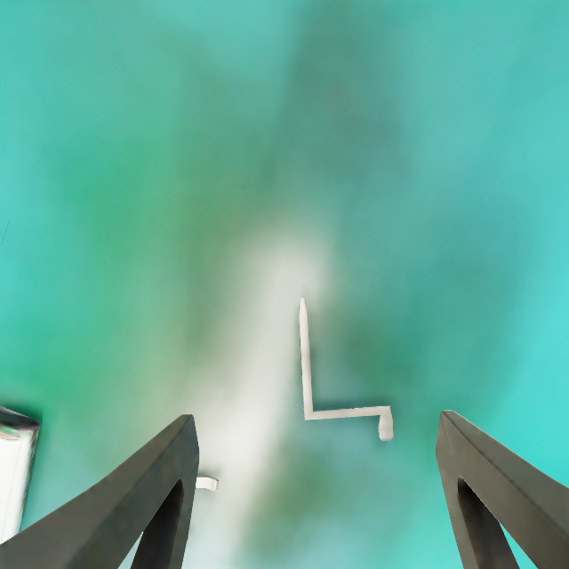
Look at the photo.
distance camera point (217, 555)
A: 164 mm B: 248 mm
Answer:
A: 164 mm
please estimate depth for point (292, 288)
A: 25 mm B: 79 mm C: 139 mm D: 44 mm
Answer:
C: 139 mm
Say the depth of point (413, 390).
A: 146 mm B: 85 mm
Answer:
A: 146 mm
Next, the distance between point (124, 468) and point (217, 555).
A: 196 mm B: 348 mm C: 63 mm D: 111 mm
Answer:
D: 111 mm
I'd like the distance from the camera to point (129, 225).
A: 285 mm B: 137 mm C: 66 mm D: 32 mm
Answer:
B: 137 mm
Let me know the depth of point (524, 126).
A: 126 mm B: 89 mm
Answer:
A: 126 mm
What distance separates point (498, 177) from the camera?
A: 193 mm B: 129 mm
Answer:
B: 129 mm
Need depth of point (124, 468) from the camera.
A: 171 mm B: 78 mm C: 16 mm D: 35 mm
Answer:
B: 78 mm
